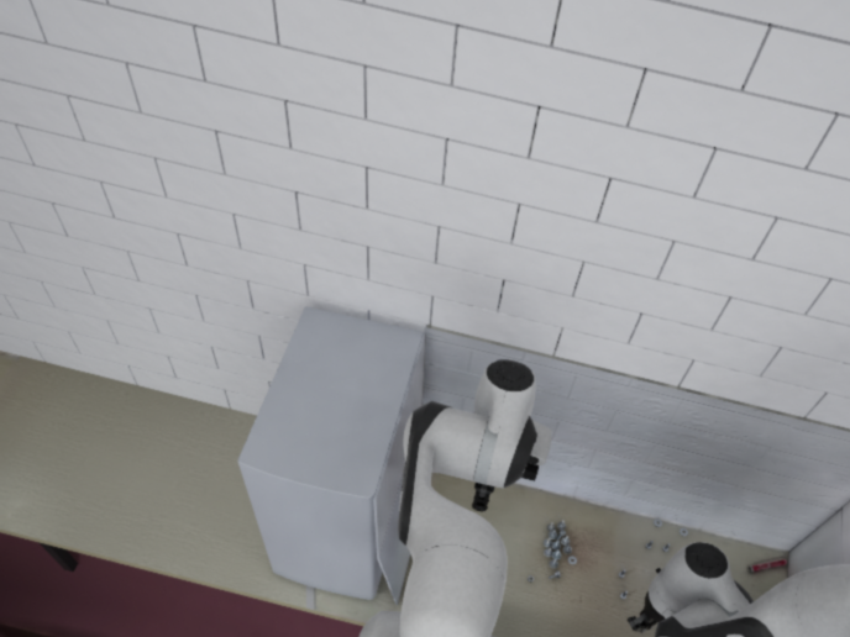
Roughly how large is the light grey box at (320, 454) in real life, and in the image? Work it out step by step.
Physical size ≈ 55.0 cm
Edges: (298, 582), (345, 314)
Size in pixels = √((345 - 298)² + (582 - 314)²) = 272 px
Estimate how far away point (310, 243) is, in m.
1.199
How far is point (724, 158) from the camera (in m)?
0.915
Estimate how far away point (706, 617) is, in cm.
115.9
